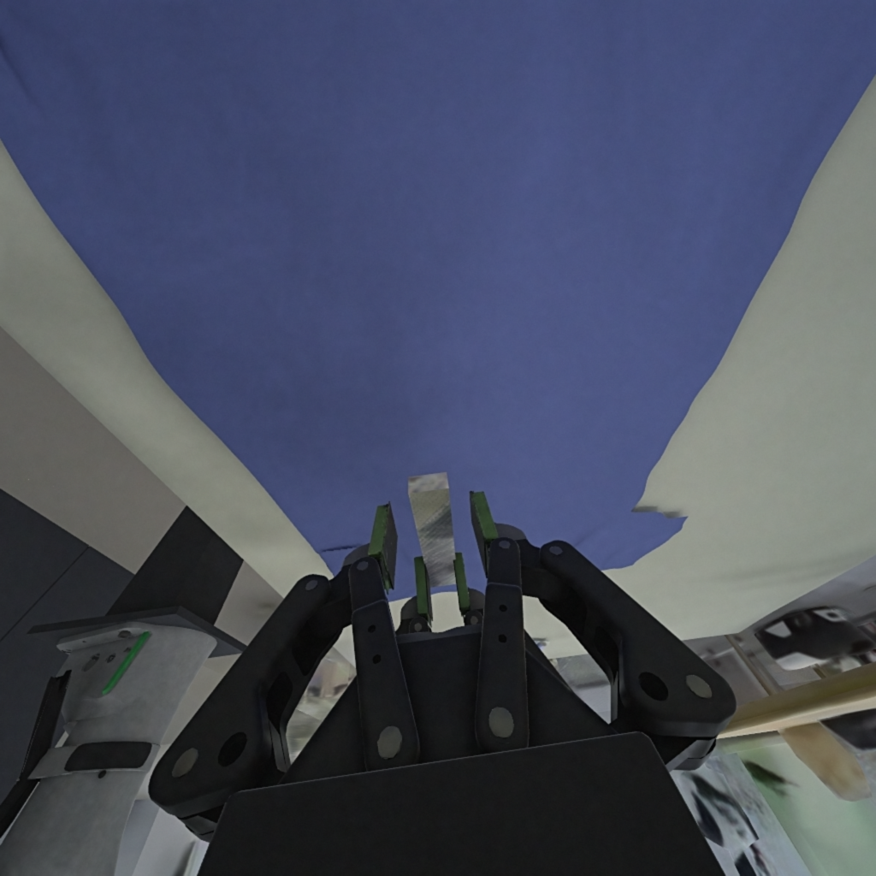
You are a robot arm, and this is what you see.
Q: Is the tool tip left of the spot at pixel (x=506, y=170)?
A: yes
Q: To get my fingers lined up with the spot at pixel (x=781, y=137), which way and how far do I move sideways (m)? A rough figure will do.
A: right by 0.21
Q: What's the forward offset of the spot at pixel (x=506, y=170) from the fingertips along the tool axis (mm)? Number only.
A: 74
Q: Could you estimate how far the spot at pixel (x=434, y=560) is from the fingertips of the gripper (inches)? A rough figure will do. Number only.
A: 2
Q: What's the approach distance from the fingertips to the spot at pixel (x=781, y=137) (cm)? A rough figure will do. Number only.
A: 8
